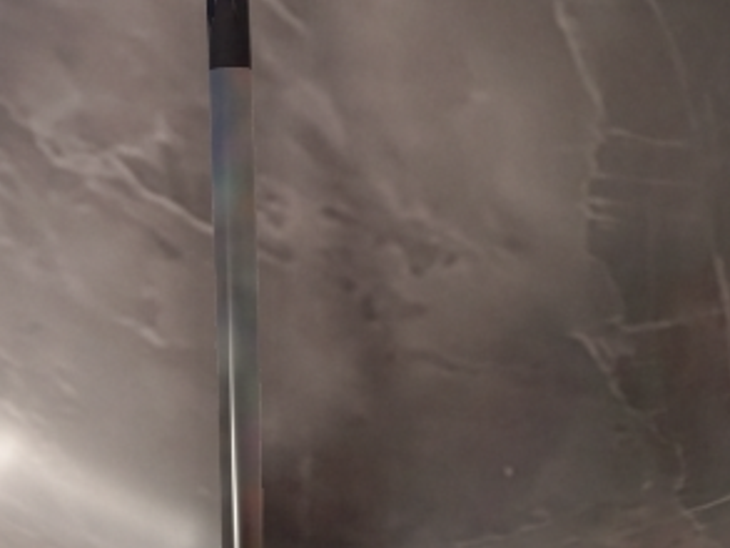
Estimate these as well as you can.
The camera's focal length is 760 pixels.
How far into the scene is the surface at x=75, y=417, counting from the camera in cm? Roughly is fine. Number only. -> 11
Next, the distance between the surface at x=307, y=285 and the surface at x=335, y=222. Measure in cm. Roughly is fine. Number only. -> 1
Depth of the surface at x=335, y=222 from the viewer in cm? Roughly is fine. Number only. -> 11
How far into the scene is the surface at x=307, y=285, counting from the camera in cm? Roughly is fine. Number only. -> 11
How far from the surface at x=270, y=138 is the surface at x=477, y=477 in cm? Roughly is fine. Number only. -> 6
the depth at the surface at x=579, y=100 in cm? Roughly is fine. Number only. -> 11
